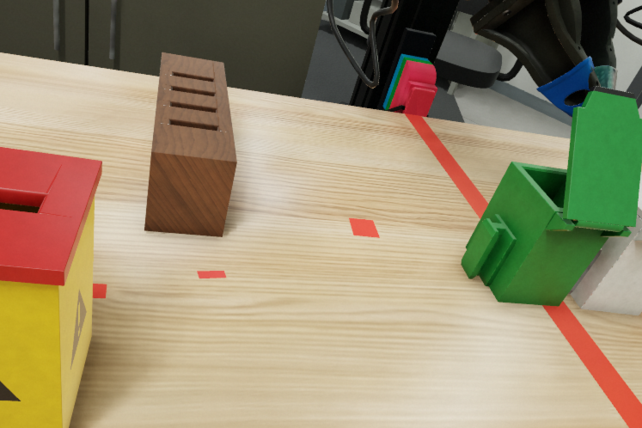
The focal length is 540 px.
From the image, the width of the rack at column 175, row 168 is estimated at 1.8 inches.
The distance separating the green container at column 598, row 197 and the rack at column 175, row 168 is roughly 9.1 inches.
